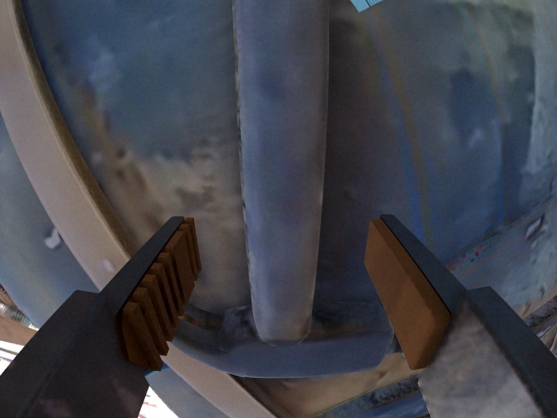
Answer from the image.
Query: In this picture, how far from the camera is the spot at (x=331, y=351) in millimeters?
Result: About 94 mm
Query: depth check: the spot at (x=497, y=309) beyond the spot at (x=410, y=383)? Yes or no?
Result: No
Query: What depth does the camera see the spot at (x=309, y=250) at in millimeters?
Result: About 75 mm
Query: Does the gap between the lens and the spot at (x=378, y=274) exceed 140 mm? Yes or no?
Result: No
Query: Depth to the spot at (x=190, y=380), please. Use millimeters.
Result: About 121 mm
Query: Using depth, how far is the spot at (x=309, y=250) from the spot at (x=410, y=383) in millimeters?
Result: About 134 mm
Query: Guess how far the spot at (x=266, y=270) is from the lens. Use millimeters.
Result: About 77 mm
